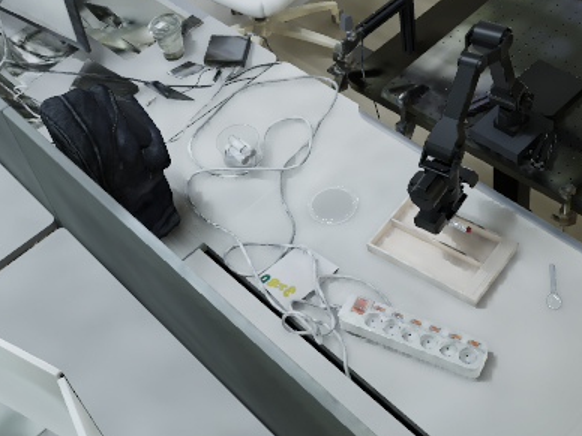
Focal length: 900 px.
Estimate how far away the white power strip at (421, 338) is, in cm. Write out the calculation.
Actual span ≈ 34.3 cm
Edge pixels: (331, 305), (484, 362)
Span in the image = √((484 − 331)² + (362 − 305)²) = 163 px
Depth = focal length × actual span ÷ span in the image = 900 × 34.3 ÷ 163 = 189.4 cm
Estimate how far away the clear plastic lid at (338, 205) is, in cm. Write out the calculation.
Actual span ≈ 12.3 cm
Edge pixels: (307, 205), (357, 205)
Span in the image = 357 − 307 = 50 px
Depth = focal length × actual span ÷ span in the image = 900 × 12.3 ÷ 50 = 221.4 cm
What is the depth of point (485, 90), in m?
2.340
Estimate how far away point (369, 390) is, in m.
1.966
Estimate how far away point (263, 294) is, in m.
2.078
